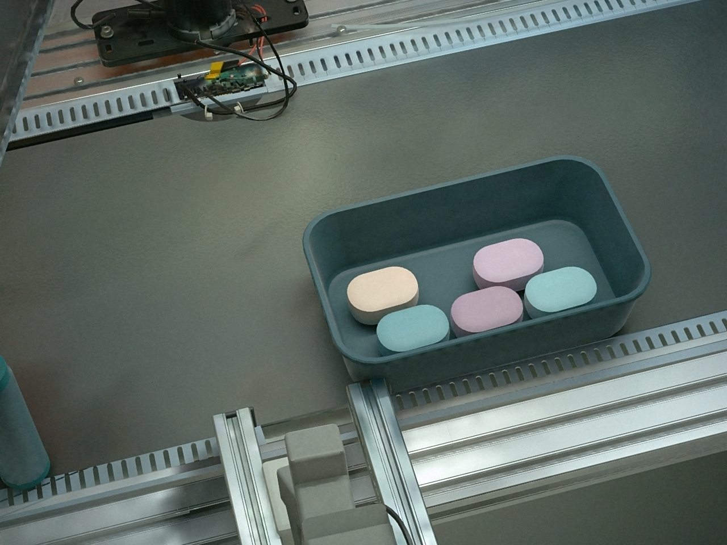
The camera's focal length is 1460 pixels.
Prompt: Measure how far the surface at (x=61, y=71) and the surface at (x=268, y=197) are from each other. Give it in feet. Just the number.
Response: 1

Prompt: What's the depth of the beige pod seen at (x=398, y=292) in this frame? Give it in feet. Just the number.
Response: 4

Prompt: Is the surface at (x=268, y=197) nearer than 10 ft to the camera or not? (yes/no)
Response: yes

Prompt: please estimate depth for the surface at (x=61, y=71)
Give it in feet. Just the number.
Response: 5

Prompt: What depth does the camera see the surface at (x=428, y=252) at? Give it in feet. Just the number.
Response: 4

